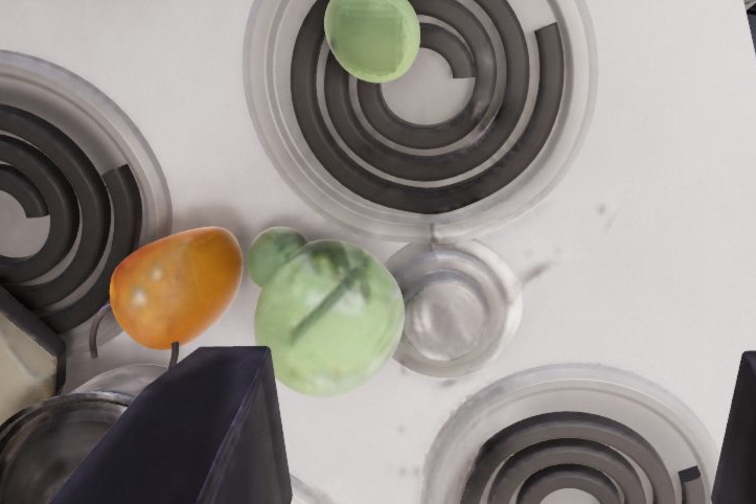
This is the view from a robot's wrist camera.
> closest to cam between the green toy lime and the metal pot at <108, 388>? Answer in a sentence.
The green toy lime sits closer.
> To pick up the pale green toy vegetable at <312, 319>, how wide is it across? Tell me briefly.
Somewhere near 2.0 inches.
> Give me the depth of the pale green toy vegetable at <312, 319>. Tell me briefly.
Depth: 9.7 inches.
